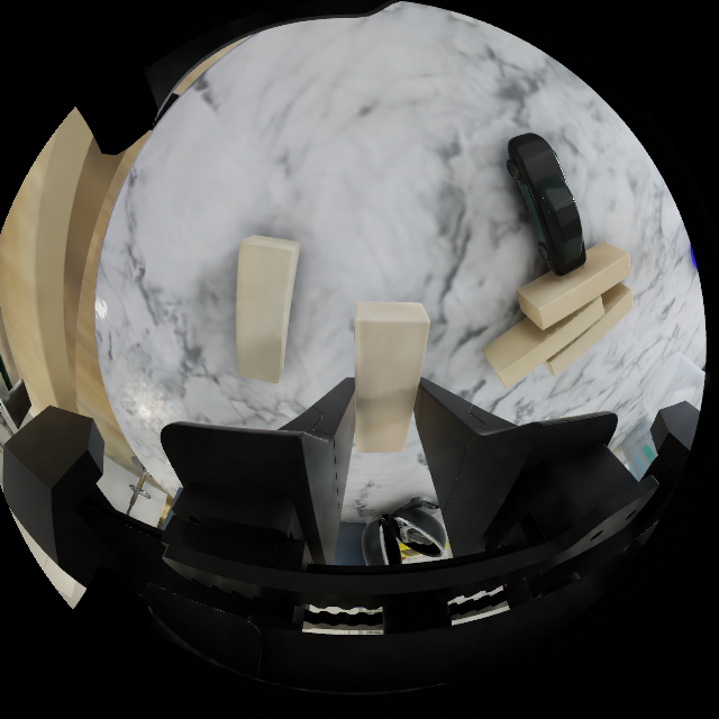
From the camera, how far is the wooden block at [388, 408]?
Answer: approximately 0.107 m
Ranking the surface at [517, 375] and the surface at [638, 425] by distance from the camera, which comes out farther?
Answer: the surface at [638, 425]
Compute the depth of the surface at [634, 455] in camera coordinates.
Answer: approximately 0.196 m
